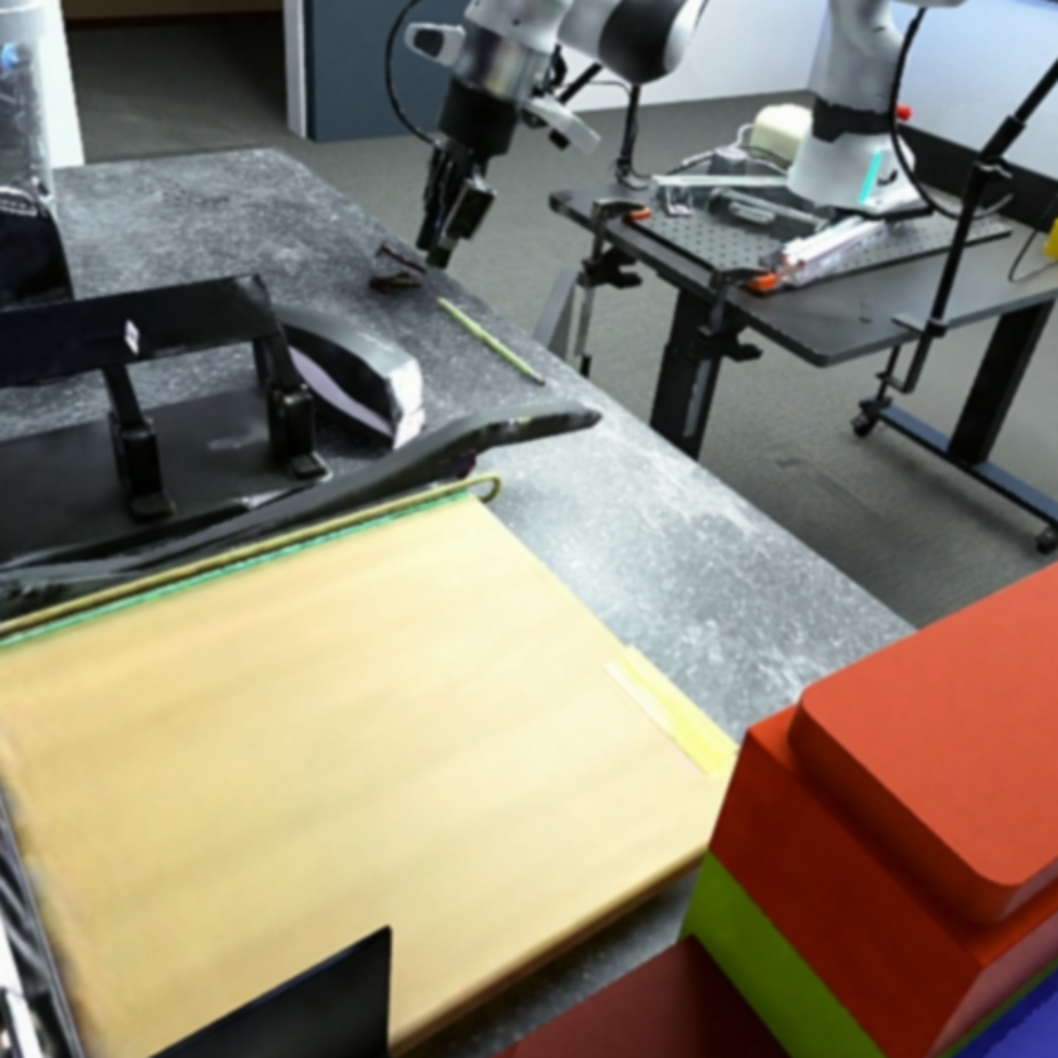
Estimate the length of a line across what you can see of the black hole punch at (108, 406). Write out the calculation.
Physical span ≈ 16.9 cm
Edges: (91, 296), (130, 550)
Apparent span = √((130 - 91)² + (550 - 296)²) = 257 px
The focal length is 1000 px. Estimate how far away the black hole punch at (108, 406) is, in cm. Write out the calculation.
Depth = focal length · physical span / apparent span = 1000 · 16.9 / 257 = 65.8 cm
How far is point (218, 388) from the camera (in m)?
0.838
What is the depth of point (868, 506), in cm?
234.3
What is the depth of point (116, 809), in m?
0.448
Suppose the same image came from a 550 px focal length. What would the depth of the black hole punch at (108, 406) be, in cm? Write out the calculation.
Depth = focal length · physical span / apparent span = 550 · 16.9 / 257 = 36.2 cm
